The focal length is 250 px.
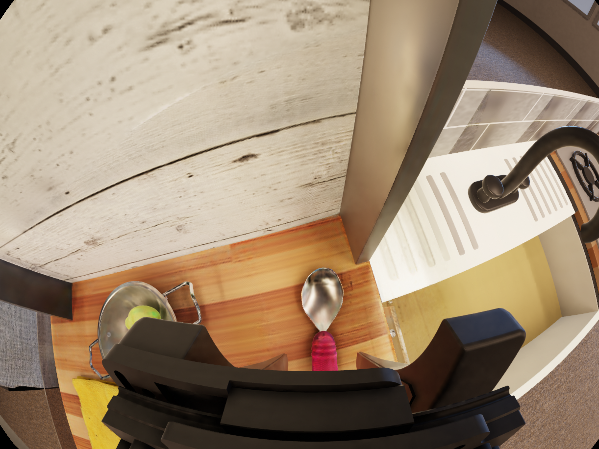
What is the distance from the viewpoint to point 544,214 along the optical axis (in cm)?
19.7

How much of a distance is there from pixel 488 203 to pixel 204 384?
0.875ft

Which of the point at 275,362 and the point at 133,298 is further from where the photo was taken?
the point at 133,298

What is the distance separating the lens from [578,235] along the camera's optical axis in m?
0.192

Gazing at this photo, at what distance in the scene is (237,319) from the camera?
0.190 metres

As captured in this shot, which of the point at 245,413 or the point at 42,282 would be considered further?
the point at 42,282

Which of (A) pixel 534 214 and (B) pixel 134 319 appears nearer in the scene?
(B) pixel 134 319

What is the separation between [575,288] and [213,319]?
18.61 inches

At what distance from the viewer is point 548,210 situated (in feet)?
0.649

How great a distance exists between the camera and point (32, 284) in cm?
14.9

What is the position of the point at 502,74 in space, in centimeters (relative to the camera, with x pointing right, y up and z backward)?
(131.7, 97.9, -104.7)

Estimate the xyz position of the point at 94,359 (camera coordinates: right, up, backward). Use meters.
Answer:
(-0.219, -0.144, -0.178)

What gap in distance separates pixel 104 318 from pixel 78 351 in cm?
9.4

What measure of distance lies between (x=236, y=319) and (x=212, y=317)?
21 mm

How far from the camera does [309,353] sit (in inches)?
6.97

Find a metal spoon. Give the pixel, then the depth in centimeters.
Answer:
[322, 283], 19.1 centimeters

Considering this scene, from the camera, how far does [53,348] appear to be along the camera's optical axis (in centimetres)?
18.0

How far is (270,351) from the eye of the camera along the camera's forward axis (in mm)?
180
